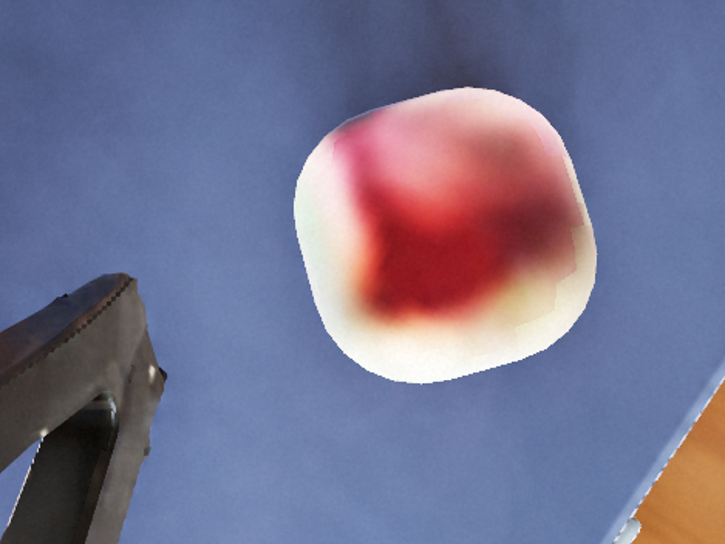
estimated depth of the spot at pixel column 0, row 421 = 8.9 cm.
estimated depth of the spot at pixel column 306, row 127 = 17.6 cm.
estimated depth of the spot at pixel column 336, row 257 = 12.0 cm.
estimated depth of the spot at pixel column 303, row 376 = 17.2 cm.
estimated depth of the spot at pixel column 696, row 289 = 16.4 cm.
